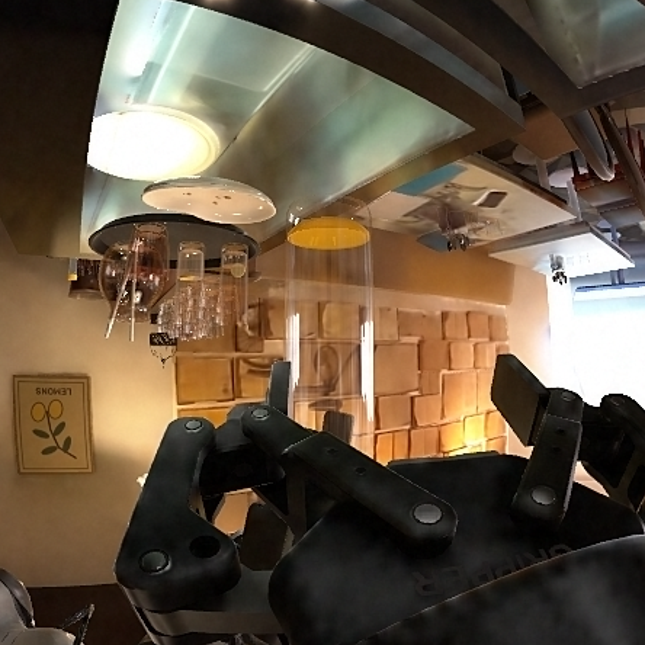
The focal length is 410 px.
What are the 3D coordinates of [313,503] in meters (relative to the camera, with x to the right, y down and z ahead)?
(-0.002, 0.044, 0.092)

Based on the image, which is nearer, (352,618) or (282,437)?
(352,618)

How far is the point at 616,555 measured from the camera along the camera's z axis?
33 millimetres

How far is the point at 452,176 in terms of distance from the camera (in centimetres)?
139.6

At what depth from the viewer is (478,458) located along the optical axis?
9.3cm

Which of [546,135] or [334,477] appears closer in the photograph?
[334,477]

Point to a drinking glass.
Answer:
(154, 240)

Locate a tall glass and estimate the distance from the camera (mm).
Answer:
(238, 295), 805 mm

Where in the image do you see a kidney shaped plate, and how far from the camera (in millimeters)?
(185, 201), 553 millimeters

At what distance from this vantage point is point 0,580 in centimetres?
38.3

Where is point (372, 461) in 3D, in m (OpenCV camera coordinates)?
(0.011, 0.030, 0.084)

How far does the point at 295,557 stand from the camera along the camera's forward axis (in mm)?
67

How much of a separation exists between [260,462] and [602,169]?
116.7cm

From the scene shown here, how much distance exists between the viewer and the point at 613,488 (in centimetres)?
9.9

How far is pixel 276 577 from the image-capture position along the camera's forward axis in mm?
64

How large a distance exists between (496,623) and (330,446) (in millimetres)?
61

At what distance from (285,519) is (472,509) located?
51 millimetres

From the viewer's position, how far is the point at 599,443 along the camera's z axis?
108mm

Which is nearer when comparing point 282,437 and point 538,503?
point 538,503

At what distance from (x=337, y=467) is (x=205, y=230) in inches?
27.90
